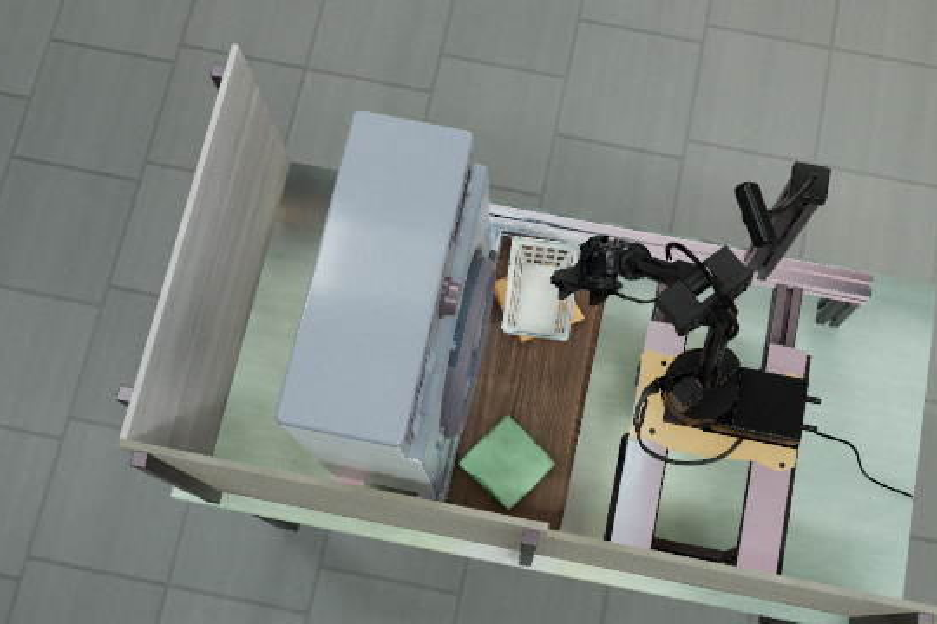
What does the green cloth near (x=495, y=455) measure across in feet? 0.3 ft
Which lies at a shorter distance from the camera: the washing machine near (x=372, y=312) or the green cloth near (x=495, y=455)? the washing machine
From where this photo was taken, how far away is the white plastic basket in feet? 6.1 ft
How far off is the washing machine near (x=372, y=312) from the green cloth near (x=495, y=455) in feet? 1.6 ft
